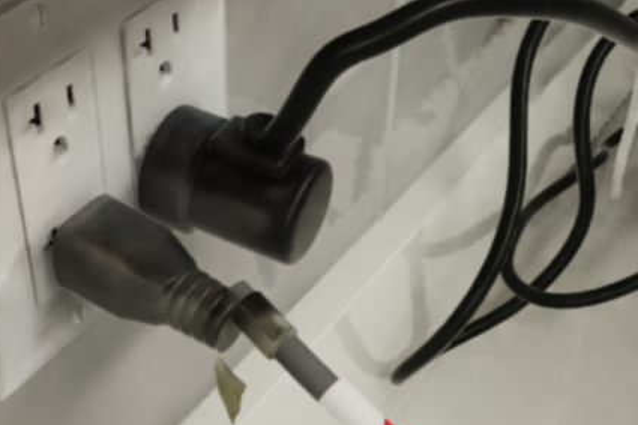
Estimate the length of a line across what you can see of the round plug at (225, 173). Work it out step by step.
True span ≈ 5.6 cm
Edge pixels: (147, 150), (328, 205)
Apparent span = √((328 − 147)² + (205 − 150)²) = 189 px
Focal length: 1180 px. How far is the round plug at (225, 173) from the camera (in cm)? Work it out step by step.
Distance = focal length × true span ÷ apparent span = 1180 × 5.6 ÷ 189 = 35.0 cm
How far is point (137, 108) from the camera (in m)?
0.332
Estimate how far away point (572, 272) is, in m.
0.707
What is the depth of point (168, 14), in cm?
32.8
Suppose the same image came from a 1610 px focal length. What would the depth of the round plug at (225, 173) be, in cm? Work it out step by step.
Distance = focal length × true span ÷ apparent span = 1610 × 5.6 ÷ 189 = 47.7 cm
